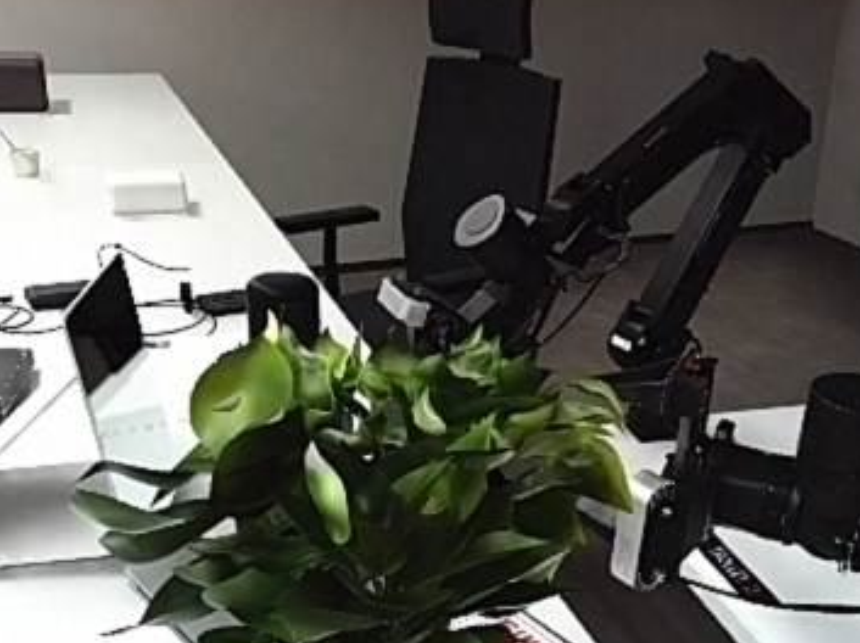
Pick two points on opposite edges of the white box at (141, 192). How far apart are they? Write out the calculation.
Physical size ≈ 13.4 cm
Opposite edges: (107, 194), (187, 191)
Size in pixels = √((187 - 107)² + (194 - 191)²) = 80 px
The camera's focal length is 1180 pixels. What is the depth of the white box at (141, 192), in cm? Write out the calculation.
Distance = focal length × physical size / size in pixels = 1180 × 13.4 / 80 = 197.7 cm
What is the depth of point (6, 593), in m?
0.967
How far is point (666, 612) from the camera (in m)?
2.387
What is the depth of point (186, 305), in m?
1.612
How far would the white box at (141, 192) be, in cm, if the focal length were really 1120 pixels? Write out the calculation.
Distance = focal length × physical size / size in pixels = 1120 × 13.4 / 80 = 187.6 cm
